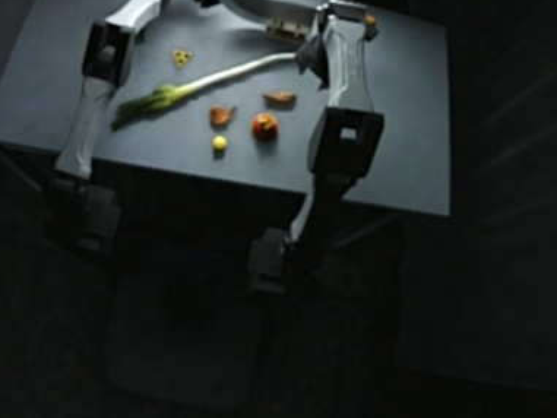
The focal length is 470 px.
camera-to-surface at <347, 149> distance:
0.7 metres.
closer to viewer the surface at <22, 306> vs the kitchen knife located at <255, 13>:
The kitchen knife located at <255, 13>.
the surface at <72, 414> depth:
1.5 metres.
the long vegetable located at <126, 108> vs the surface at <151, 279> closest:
The long vegetable located at <126, 108>.
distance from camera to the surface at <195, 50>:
1.1 metres.
